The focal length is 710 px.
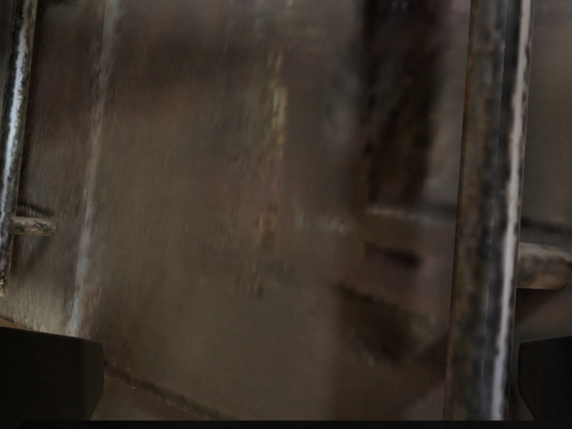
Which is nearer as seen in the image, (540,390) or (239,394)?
(540,390)

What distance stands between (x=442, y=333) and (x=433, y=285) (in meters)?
0.01

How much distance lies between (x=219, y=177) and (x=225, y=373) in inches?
2.73

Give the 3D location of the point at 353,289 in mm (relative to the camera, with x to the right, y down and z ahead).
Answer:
(19, 21, 198)

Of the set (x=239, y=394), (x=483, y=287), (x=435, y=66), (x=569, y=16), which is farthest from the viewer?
(x=239, y=394)

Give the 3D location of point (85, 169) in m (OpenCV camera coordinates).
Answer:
(-0.101, -0.023, 0.355)

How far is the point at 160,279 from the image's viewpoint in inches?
11.15

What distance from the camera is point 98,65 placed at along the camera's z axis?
1.162 feet

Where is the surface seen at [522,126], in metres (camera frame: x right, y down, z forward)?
(0.044, -0.016, 0.132)

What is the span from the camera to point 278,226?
0.23 metres

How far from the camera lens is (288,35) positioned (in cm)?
23.2

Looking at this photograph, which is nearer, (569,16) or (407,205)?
(569,16)

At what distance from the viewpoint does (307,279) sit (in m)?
0.21

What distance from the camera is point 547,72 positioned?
6.17 inches

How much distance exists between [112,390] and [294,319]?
0.14 meters

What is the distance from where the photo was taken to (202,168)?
266mm

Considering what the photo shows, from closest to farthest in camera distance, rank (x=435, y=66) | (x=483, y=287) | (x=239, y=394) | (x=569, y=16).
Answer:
(x=483, y=287) → (x=569, y=16) → (x=435, y=66) → (x=239, y=394)

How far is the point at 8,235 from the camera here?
361mm

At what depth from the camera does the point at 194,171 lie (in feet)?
0.89

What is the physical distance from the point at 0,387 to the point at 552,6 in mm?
135

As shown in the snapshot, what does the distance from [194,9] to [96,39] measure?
98 millimetres

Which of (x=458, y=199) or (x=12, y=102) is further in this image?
(x=12, y=102)

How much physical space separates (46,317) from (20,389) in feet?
0.92
